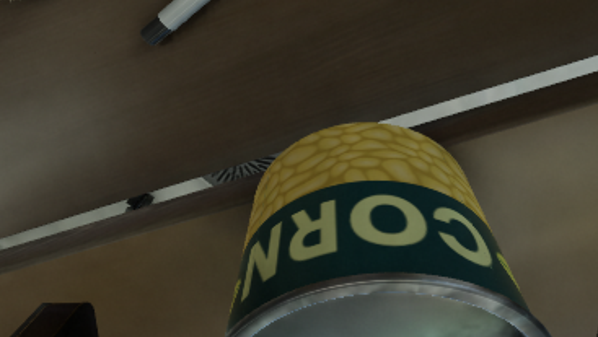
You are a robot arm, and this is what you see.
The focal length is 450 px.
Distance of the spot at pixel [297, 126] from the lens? approx. 26.3 centimeters
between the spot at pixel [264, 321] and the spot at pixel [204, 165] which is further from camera the spot at pixel [204, 165]
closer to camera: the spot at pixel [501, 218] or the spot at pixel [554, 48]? the spot at pixel [501, 218]
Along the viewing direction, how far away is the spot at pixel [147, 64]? approx. 24.8 centimeters
